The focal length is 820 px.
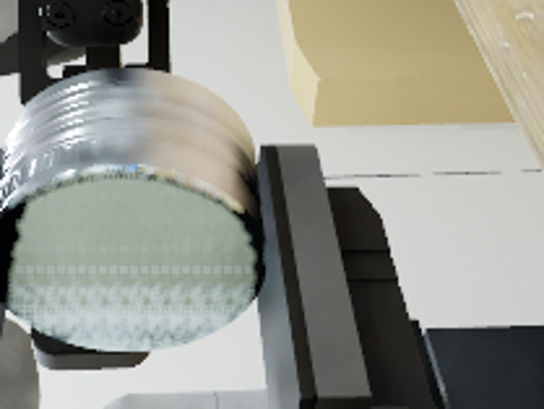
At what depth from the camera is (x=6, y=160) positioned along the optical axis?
10.0 cm

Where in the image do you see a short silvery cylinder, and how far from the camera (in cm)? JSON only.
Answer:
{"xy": [81, 253], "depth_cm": 9.8}

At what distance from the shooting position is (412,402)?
3.36 inches

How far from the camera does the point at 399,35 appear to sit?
170.2 centimetres

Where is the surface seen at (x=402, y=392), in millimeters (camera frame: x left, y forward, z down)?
(-12, 86, 18)

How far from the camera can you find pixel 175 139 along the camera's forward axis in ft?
0.310

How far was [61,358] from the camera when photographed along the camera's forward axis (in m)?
0.148

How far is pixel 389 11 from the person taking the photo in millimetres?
1760

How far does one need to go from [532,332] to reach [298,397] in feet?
2.026

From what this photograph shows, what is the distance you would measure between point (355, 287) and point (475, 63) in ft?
5.344

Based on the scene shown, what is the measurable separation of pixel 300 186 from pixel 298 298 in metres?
0.016

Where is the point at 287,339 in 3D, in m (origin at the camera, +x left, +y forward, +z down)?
(-0.001, 0.087, 0.014)

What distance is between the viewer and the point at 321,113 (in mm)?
1652

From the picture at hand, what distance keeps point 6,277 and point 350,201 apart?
4.3 centimetres

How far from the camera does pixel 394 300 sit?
0.094 meters
